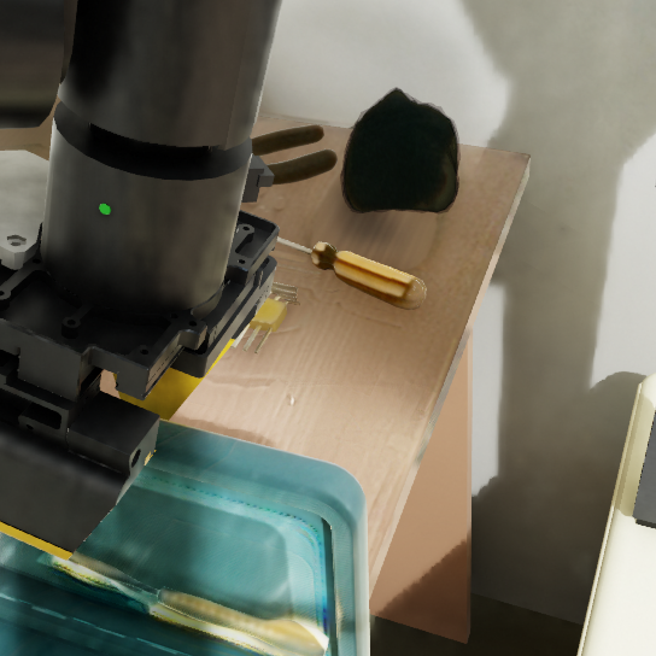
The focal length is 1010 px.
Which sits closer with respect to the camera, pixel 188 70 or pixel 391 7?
pixel 188 70

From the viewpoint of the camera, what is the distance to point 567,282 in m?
0.816

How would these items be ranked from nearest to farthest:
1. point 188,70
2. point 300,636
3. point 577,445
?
1. point 188,70
2. point 300,636
3. point 577,445

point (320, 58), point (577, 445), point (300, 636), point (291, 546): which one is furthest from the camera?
point (577, 445)

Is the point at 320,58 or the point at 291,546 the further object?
the point at 320,58

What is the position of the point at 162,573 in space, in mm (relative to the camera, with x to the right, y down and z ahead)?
(-72, 107, 439)

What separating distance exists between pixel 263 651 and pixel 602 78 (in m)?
0.435

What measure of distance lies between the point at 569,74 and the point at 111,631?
458 mm

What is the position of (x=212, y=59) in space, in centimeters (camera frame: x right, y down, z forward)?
(-2.9, -6.7, 25.0)

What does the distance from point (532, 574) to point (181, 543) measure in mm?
823

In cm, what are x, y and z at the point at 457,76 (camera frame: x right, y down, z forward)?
(9.1, -17.6, 71.1)

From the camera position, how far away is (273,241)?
1.133ft

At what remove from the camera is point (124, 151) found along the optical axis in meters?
0.273

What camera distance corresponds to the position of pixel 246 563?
0.409 meters

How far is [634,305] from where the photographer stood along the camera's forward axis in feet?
2.649

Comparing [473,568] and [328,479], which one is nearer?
[328,479]

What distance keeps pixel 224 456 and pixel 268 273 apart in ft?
0.223

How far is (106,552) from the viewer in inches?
17.50

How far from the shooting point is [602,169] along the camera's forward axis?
2.377ft

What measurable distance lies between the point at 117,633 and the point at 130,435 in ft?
0.702

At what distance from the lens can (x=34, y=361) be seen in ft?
0.911

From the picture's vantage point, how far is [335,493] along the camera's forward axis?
0.349m

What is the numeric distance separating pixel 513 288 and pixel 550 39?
0.237 metres
